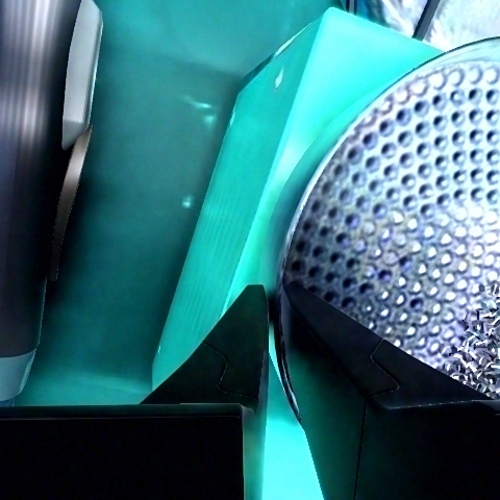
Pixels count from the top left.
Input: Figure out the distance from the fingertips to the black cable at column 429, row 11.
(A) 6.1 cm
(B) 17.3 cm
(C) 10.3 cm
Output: (B)
